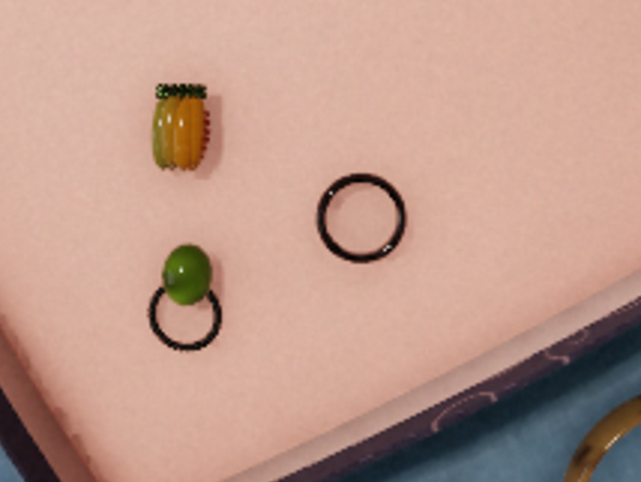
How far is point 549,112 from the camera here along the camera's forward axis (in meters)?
0.169

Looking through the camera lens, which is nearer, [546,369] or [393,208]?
[546,369]

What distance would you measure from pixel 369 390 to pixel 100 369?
7.1 centimetres

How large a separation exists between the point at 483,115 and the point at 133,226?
0.091 m

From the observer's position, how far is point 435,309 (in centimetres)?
17.7

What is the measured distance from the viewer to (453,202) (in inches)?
6.80

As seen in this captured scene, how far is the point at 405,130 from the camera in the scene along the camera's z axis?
0.170 metres

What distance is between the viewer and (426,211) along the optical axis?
0.568 feet

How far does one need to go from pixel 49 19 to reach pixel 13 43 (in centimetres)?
1.2

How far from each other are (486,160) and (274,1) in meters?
0.065

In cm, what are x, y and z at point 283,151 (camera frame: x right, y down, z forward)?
(-0.9, -2.2, 17.1)

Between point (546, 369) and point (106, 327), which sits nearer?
point (546, 369)

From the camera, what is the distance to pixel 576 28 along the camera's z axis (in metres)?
0.166

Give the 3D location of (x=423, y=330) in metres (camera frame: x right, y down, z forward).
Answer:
(0.026, 0.023, 0.177)

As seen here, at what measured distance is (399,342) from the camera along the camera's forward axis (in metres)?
0.178

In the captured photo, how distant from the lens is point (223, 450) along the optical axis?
183 millimetres
